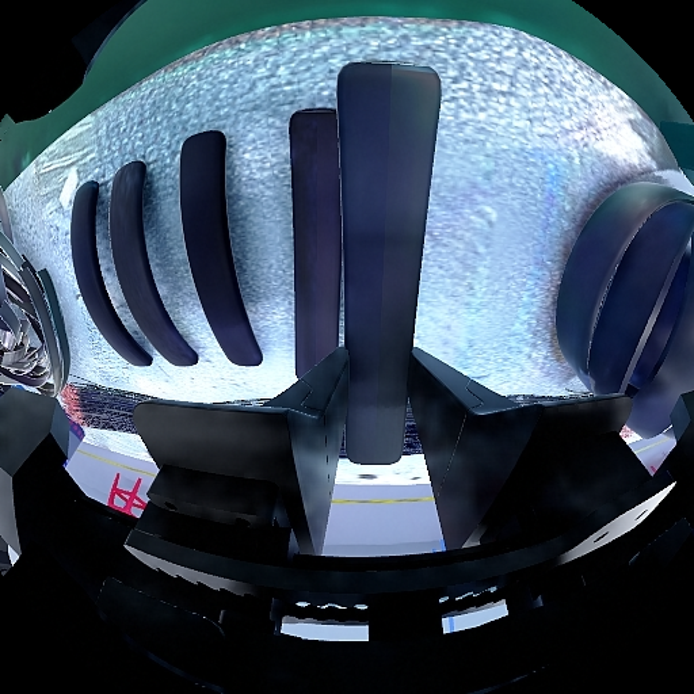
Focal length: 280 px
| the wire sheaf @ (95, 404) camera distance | 22.0 centimetres |
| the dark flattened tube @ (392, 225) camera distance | 7.6 centimetres |
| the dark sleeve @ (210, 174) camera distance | 10.5 centimetres |
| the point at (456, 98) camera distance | 9.1 centimetres |
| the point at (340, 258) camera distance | 13.7 centimetres |
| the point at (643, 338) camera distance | 8.8 centimetres |
